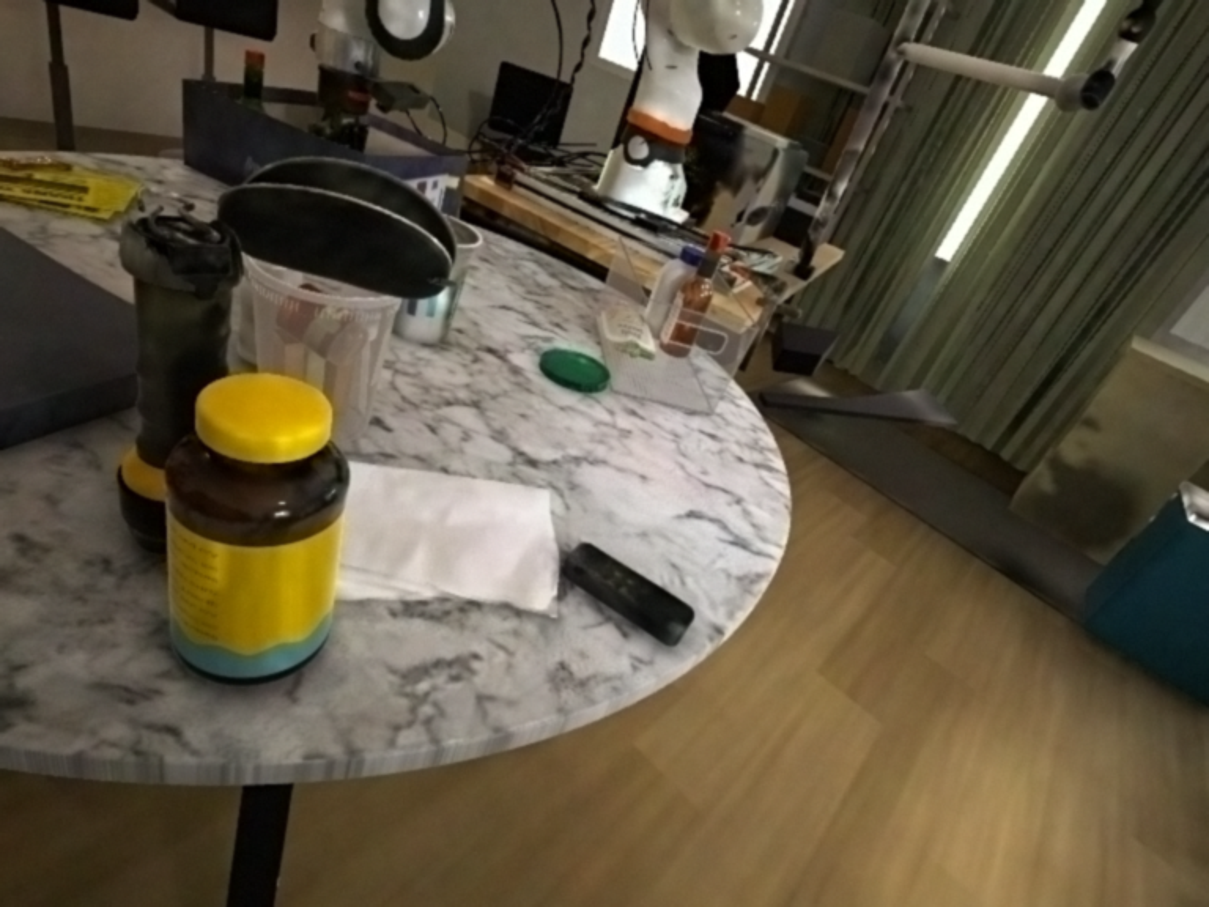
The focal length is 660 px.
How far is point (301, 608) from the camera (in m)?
0.341
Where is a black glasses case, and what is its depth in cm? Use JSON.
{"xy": [312, 221], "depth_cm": 43.2}
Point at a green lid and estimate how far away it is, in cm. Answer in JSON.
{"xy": [578, 369], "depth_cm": 80.7}
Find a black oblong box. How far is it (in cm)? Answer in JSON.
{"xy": [633, 596], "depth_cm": 48.9}
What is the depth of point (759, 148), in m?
1.435
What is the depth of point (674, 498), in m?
0.654
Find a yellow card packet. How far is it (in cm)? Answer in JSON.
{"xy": [52, 186], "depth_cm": 77.1}
